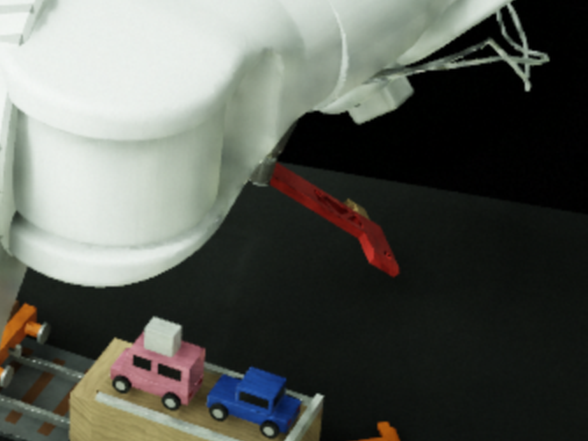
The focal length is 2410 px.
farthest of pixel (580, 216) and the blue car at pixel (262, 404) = Pixel (580, 216).
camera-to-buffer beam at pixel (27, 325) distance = 1.90 m.
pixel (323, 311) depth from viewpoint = 2.02 m.
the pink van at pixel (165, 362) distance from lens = 1.80 m.
